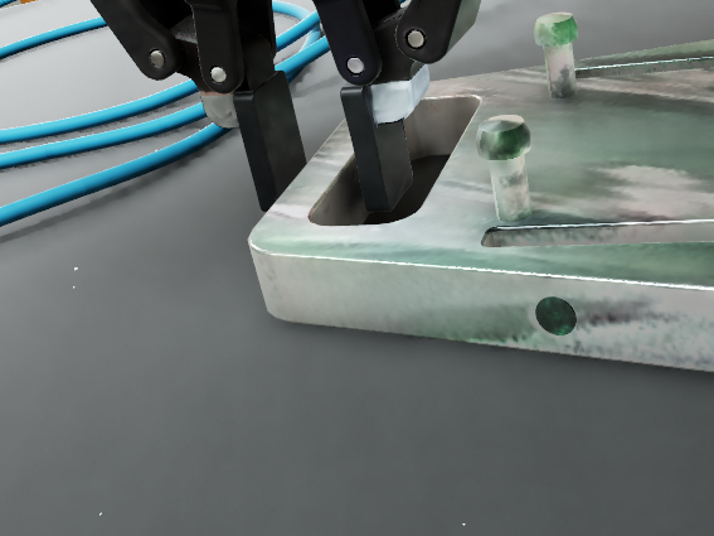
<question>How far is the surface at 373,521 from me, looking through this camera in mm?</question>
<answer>195 mm</answer>
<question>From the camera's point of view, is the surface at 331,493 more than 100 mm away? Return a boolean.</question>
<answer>True</answer>
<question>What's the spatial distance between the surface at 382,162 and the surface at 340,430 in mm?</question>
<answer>93 mm</answer>
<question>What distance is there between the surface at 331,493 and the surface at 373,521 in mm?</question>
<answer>13 mm</answer>
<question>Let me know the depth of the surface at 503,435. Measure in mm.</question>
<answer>209 mm</answer>
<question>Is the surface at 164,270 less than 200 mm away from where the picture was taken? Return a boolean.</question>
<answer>False</answer>
